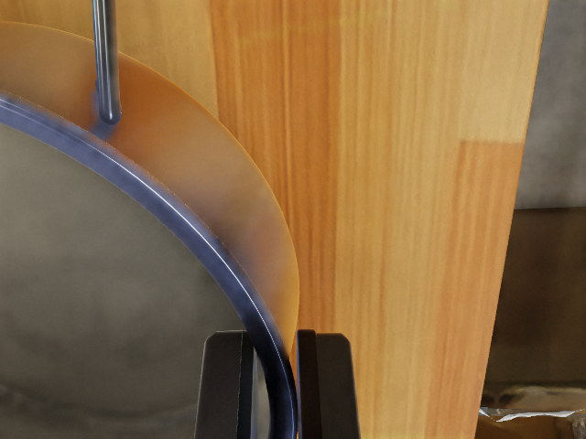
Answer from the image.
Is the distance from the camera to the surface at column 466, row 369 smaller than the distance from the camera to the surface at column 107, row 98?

No

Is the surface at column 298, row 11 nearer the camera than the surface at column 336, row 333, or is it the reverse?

The surface at column 336, row 333

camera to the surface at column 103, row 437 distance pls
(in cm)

14.6 cm

